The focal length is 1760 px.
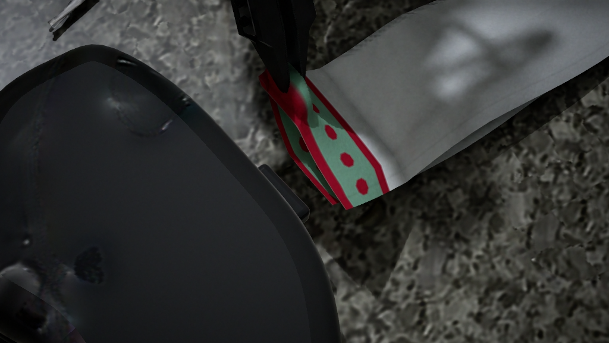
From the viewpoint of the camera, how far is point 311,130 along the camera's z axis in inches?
33.97

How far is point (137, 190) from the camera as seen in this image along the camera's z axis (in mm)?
835

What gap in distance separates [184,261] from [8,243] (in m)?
0.082

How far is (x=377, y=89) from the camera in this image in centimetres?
90.9

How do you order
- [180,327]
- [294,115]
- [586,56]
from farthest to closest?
[586,56]
[294,115]
[180,327]

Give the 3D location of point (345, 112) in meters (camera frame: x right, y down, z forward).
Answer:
(0.021, -0.030, 0.899)

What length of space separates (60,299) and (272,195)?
0.365 feet

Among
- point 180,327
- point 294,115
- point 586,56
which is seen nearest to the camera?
point 180,327

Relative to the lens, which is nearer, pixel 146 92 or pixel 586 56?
pixel 146 92

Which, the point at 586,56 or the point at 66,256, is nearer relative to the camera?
the point at 66,256

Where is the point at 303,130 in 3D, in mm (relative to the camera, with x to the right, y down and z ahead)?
(0, -20, 860)

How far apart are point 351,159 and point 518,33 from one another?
4.95 inches

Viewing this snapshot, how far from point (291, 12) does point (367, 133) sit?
9.0 centimetres

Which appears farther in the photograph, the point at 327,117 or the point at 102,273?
the point at 327,117

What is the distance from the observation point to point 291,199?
33.90 inches

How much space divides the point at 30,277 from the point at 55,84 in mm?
100

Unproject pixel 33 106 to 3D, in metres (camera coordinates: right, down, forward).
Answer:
(-0.131, -0.031, 0.850)

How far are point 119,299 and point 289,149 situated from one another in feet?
0.391

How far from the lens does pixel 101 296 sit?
2.667ft

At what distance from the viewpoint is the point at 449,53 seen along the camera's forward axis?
915 mm

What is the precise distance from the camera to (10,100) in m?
0.852

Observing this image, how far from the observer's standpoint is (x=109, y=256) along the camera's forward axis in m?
0.821

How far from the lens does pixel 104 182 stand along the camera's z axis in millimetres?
836
